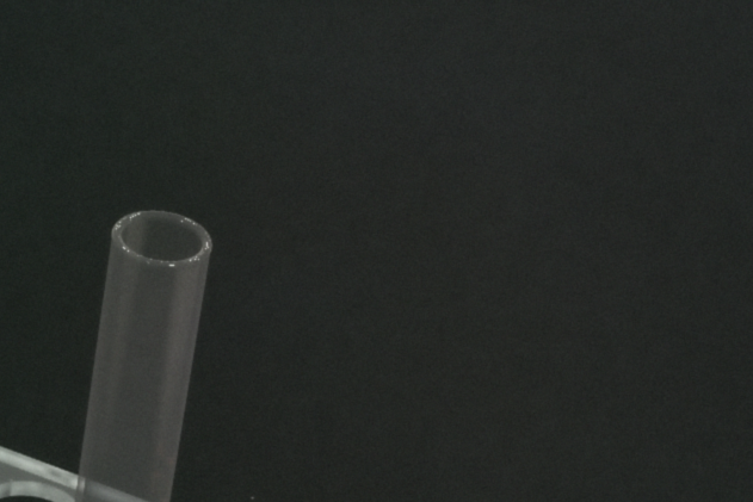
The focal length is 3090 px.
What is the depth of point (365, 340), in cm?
73.9
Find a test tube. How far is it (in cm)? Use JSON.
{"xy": [167, 283], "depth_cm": 48.0}
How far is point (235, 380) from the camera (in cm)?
71.7
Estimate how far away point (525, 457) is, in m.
0.712
